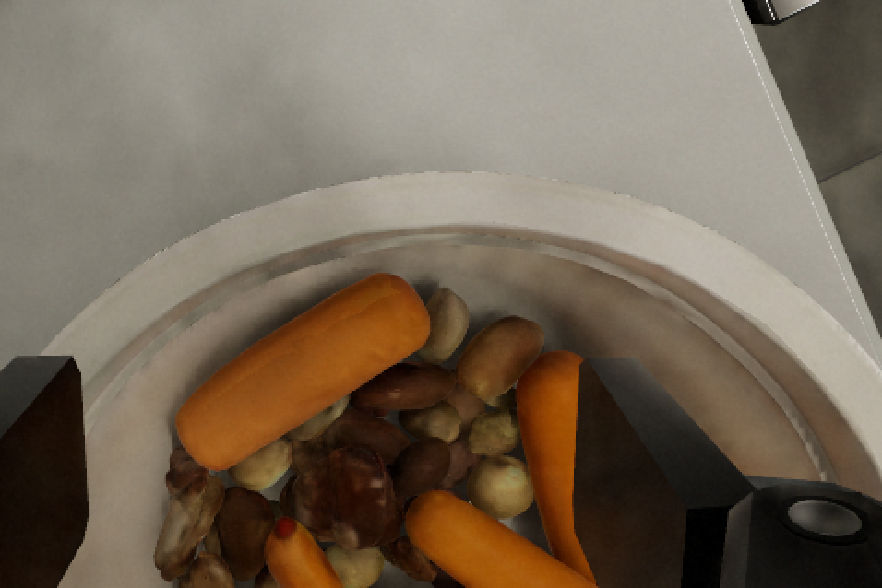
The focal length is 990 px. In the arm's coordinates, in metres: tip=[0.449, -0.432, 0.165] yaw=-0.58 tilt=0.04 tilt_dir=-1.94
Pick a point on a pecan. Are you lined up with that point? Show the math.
Pecan: pixel (357, 518)
Where the gripper would land: (331, 275)
Gap right in the image ~ 0.005 m
Gap up in the image ~ -0.046 m
Image right, in the arm's axes = (cos(yaw), sin(yaw)) = (cos(-0.58), sin(-0.58)) = (0.836, -0.548)
Image up, in the arm's axes = (-sin(yaw), cos(yaw)) = (0.548, 0.836)
Move = gap right * image right + gap up * image up = 0.005 * (0.836, -0.548) + (-0.046) * (0.548, 0.836) = (-0.021, -0.041) m
New position = tip + move = (0.449, -0.432) + (-0.021, -0.041) = (0.428, -0.473) m
Distance to move = sqrt((-0.021)**2 + (-0.041)**2) = 0.046 m
Lined up (within 0.02 m)? 0.046 >= 0.02, so no
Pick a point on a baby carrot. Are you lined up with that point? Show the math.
Baby carrot: pixel (272, 380)
Where the gripper would land: (331, 275)
Gap right in the image ~ -0.011 m
Gap up in the image ~ -0.017 m
Image right, in the arm's axes = (cos(yaw), sin(yaw)) = (cos(-0.58), sin(-0.58)) = (0.836, -0.548)
Image up, in the arm's axes = (-sin(yaw), cos(yaw)) = (0.548, 0.836)
Move = gap right * image right + gap up * image up = -0.011 * (0.836, -0.548) + (-0.017) * (0.548, 0.836) = (-0.019, -0.008) m
New position = tip + move = (0.449, -0.432) + (-0.019, -0.008) = (0.430, -0.440) m
Distance to move = sqrt((-0.019)**2 + (-0.008)**2) = 0.021 m
Lined up (within 0.02 m)? 0.021 >= 0.02, so no
